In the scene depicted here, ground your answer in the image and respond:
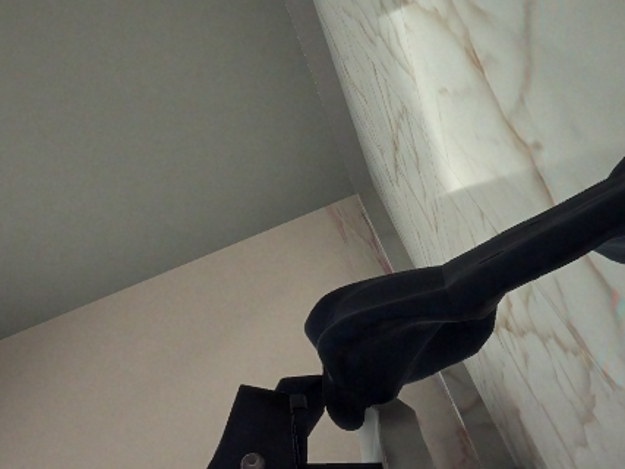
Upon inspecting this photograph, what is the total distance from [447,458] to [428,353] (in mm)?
1637

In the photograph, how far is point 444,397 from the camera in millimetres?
1720

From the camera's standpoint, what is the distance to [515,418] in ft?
3.867

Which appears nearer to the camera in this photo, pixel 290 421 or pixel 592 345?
pixel 290 421

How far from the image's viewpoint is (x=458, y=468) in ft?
5.104

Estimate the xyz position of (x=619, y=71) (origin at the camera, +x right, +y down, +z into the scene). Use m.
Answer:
(0.194, -0.103, 0.315)

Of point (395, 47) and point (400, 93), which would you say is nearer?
point (395, 47)

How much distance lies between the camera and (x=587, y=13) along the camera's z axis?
323mm

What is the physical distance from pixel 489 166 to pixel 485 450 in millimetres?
1237

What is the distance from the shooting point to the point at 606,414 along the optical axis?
58.0 centimetres

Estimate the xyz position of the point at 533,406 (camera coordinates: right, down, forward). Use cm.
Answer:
(41.9, 32.6, 94.2)

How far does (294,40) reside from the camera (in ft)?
6.398

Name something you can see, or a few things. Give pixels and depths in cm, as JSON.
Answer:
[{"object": "dark navy cloth", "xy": [357, 327], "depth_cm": 11.5}]

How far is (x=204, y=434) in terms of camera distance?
75.65 inches

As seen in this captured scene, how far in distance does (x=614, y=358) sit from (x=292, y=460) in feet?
1.656

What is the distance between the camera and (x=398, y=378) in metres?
0.127

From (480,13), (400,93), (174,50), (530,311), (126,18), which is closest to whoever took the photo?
(480,13)

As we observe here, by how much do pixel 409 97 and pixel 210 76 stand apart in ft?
4.152
